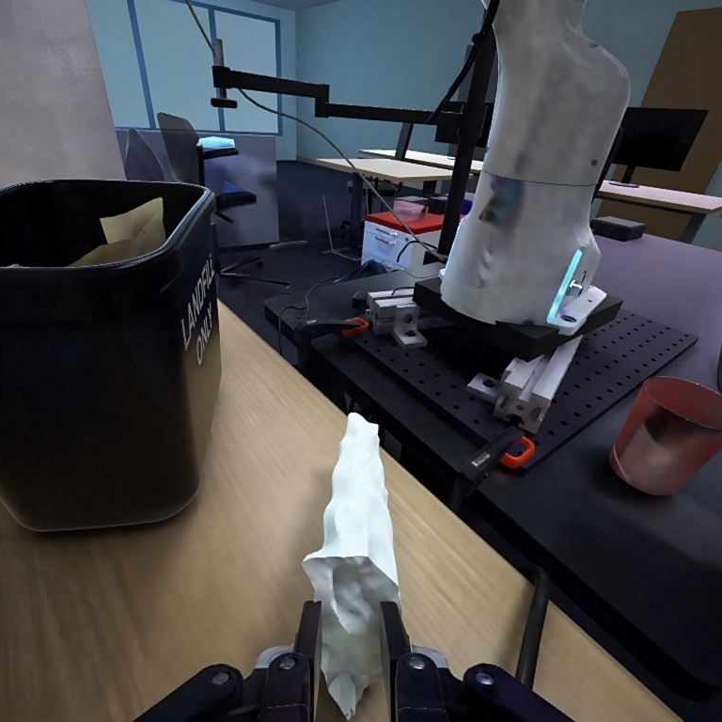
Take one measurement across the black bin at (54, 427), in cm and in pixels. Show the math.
Real size ≈ 22.7 cm
Edges: (38, 180), (50, 531)
Size in pixels = √((50 − 38)² + (531 − 180)²) = 351 px
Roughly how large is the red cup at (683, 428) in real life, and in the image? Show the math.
Real size ≈ 10.1 cm
Edges: (652, 494), (703, 386)
Size in pixels = √((703 − 652)² + (494 − 386)²) = 119 px
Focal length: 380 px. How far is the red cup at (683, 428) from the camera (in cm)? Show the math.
Depth = focal length × real size / size in pixels = 380 × 10.1 / 119 = 32.3 cm
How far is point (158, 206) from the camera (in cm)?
20.6
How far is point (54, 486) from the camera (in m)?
0.197
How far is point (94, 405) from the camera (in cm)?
17.1
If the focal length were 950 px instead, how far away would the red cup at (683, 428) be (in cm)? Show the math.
Depth = focal length × real size / size in pixels = 950 × 10.1 / 119 = 80.6 cm
